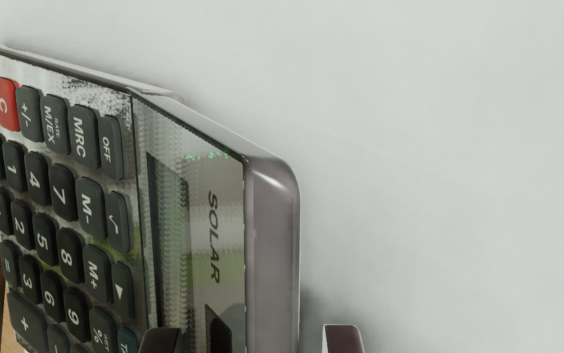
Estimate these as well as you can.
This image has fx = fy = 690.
[INFO] additional distance the surface at 23,335 beyond the surface at 216,239: 104 millimeters
[INFO] additional distance the surface at 169,224 beyond the surface at 467,66: 32 millimeters
[INFO] additional distance the surface at 227,40 beyond the surface at 218,249: 27 millimeters
